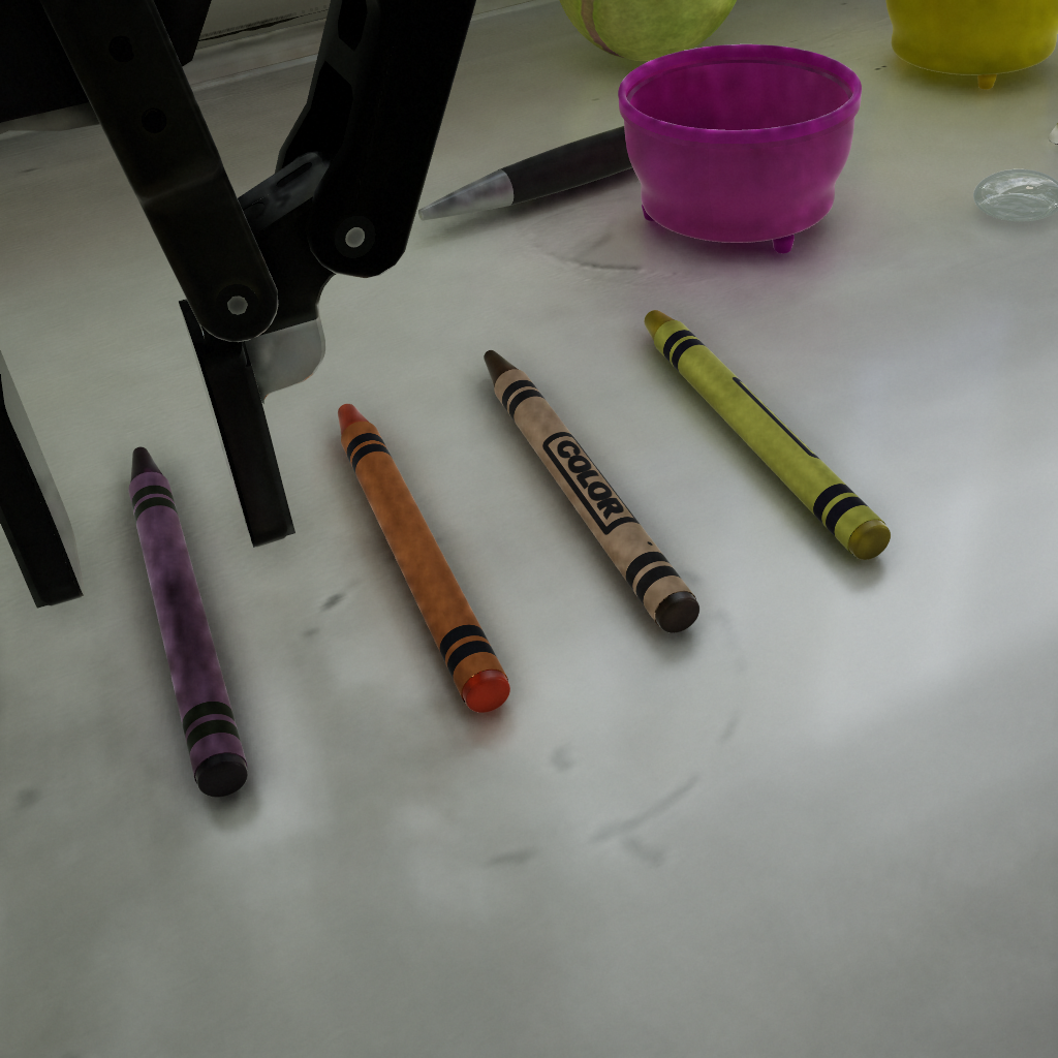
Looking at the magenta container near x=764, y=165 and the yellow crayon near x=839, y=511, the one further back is the magenta container.
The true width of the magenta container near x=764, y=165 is 5.3 cm.
